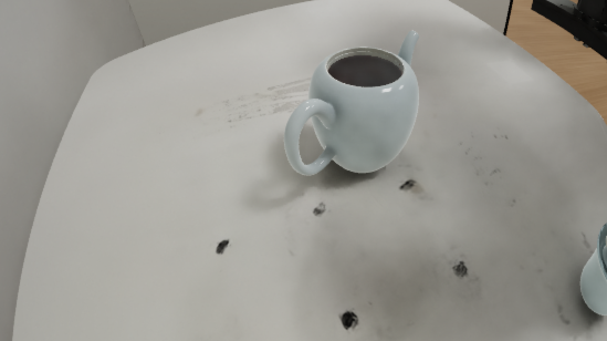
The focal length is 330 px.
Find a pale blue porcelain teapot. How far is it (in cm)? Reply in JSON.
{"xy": [378, 99], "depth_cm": 17.1}
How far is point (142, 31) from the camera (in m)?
0.768
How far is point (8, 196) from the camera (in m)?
0.239
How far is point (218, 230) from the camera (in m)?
0.214
